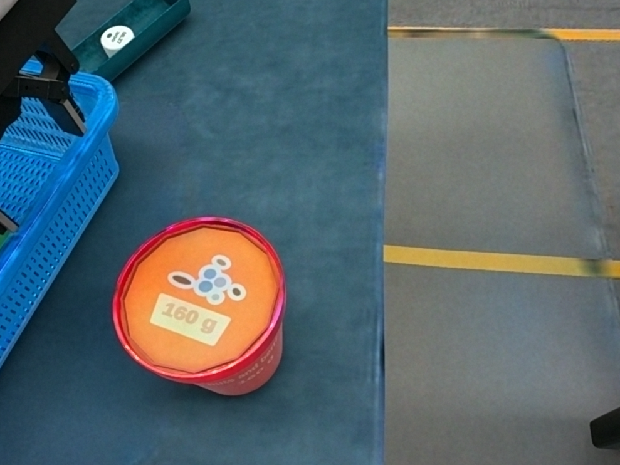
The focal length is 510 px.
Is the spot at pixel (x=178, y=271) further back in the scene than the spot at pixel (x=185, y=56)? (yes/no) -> no
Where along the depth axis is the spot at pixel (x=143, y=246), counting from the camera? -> around 352 mm
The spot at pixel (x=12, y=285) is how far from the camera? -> around 419 mm
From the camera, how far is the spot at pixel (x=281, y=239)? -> around 493 mm
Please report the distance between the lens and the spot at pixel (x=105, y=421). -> around 416 mm
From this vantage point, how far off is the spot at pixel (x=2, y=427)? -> around 420 mm
